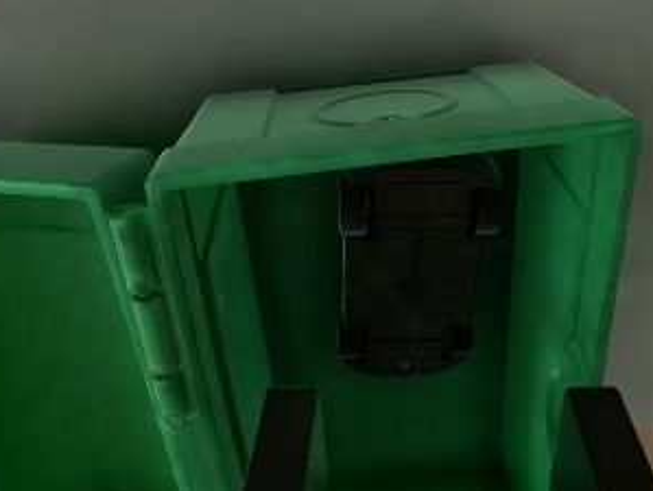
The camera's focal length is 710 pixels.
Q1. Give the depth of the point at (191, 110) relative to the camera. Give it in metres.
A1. Around 0.164 m

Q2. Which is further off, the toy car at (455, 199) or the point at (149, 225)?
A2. The toy car at (455, 199)

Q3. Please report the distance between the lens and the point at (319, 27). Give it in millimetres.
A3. Around 157 mm

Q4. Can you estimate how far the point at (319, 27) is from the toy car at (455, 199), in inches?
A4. Around 1.9 in

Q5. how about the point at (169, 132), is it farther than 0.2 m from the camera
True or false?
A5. False

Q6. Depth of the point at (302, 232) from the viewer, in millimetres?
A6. Around 175 mm

